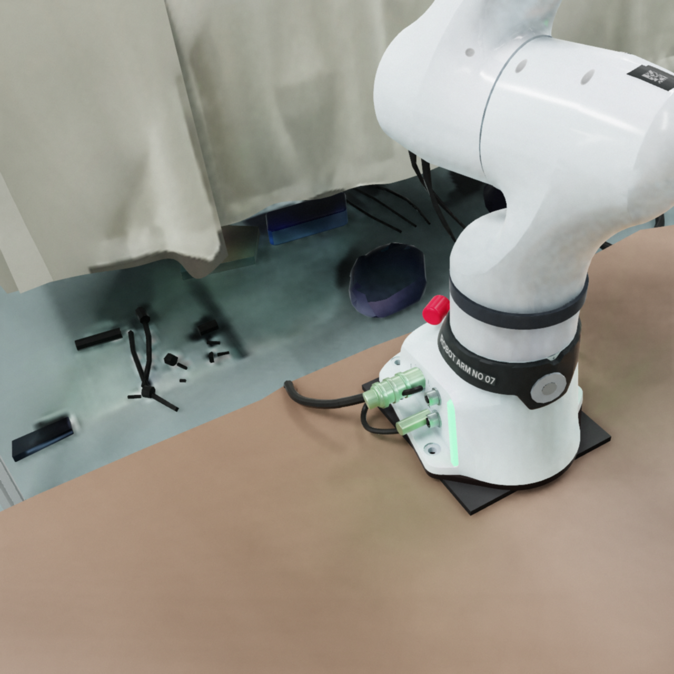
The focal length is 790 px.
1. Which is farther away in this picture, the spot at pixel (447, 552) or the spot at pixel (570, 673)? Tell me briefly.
The spot at pixel (447, 552) is the more distant one.
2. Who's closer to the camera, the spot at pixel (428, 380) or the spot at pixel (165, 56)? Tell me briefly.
The spot at pixel (428, 380).
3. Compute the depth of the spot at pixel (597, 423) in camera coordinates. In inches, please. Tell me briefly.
31.4 in.
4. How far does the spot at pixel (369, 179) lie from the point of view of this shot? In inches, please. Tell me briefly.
About 63.2 in.
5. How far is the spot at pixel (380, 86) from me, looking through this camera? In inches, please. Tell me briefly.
23.5 in or so.
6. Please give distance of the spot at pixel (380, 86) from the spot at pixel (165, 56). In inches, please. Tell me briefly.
The distance is about 30.0 in.
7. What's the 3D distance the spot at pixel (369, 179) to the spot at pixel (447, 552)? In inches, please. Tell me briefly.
roughly 41.0 in
